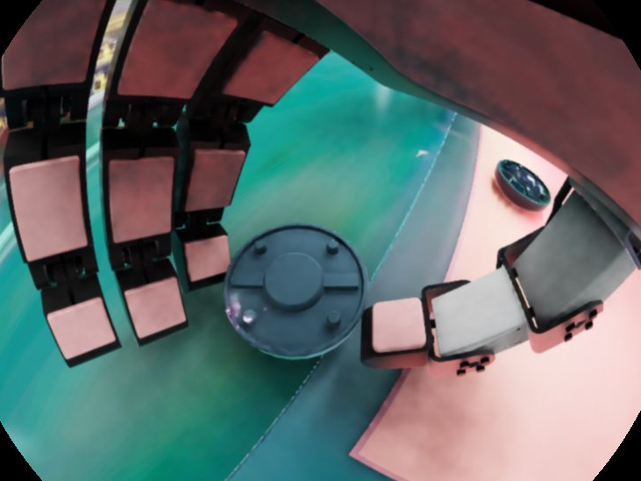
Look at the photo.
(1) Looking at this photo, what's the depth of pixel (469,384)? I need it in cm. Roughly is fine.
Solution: Approx. 10 centimeters.
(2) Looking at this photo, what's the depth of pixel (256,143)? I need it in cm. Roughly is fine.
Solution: Approx. 25 centimeters.
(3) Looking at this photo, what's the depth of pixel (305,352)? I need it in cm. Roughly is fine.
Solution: Approx. 10 centimeters.
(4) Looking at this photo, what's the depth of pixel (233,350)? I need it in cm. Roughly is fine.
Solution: Approx. 12 centimeters.
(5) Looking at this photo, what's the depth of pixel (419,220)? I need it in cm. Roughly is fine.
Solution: Approx. 18 centimeters.
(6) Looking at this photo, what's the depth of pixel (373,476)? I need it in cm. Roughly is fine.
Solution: Approx. 8 centimeters.
